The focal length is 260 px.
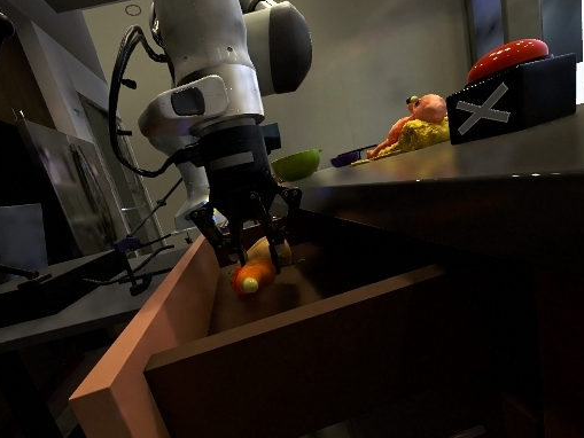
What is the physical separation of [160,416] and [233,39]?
0.313 metres

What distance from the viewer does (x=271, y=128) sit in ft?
1.171

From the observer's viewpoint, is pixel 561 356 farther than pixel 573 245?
Yes

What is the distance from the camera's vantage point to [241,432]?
151mm

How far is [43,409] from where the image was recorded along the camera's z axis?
2.912 ft

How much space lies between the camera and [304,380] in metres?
0.156

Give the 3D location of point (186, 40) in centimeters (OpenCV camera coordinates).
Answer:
(-10.0, -16.5, 24.5)

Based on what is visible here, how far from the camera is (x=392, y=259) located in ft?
1.260

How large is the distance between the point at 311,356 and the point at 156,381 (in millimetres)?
92

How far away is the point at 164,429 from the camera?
5.41 inches

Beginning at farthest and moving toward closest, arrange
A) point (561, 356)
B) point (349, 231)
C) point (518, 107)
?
point (349, 231), point (518, 107), point (561, 356)

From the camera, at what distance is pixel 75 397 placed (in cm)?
10.2

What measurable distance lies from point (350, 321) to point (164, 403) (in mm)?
121

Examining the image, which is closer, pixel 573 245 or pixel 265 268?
pixel 573 245

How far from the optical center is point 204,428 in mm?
145

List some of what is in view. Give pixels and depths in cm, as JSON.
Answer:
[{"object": "green bowl", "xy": [289, 171], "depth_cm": 92.6}, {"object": "orange carrot", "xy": [246, 282], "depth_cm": 20.2}, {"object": "black box", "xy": [498, 98], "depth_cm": 37.7}]

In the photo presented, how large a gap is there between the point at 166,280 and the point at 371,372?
204 millimetres

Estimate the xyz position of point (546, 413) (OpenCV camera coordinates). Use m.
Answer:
(0.143, 0.111, 0.154)
